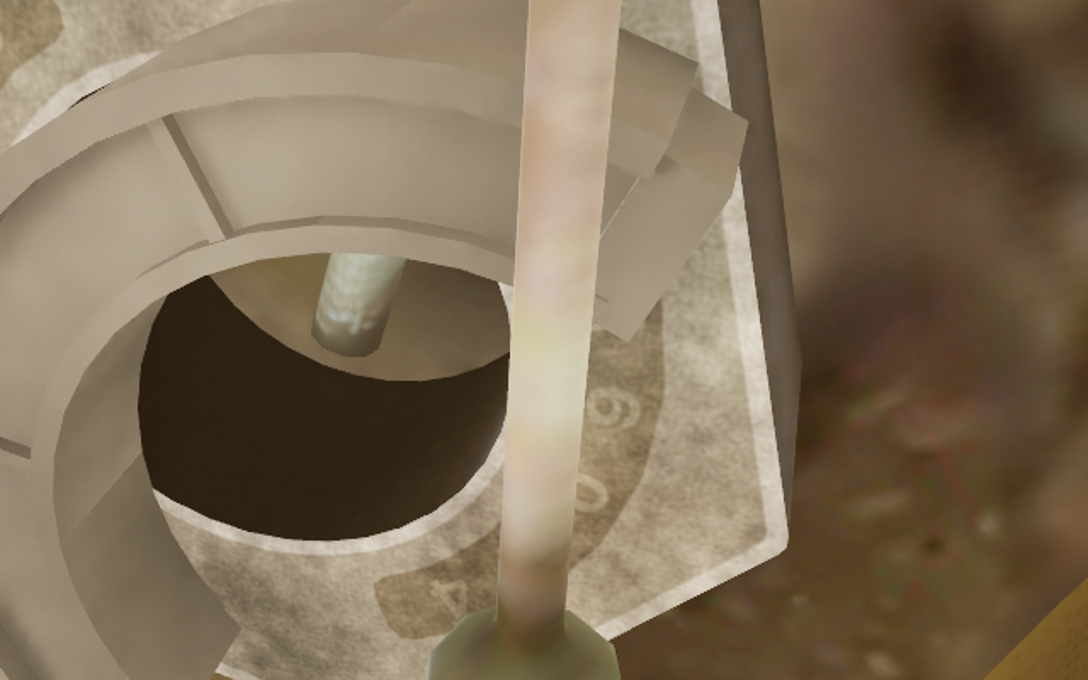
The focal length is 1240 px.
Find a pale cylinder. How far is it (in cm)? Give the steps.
Position in the image: (349, 330)
Edges: (321, 292), (389, 311)
Size in the image = √((389 - 321)² + (311 - 292)²) = 71 px
Actual size ≈ 1.1 cm
Depth = focal length × actual size / size in the image = 1240 × 1.1 / 71 = 19.2 cm
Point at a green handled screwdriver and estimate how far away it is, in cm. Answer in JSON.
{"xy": [548, 301], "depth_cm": 5.8}
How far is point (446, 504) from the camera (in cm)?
16.8
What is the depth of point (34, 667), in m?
0.172
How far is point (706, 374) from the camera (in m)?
0.149
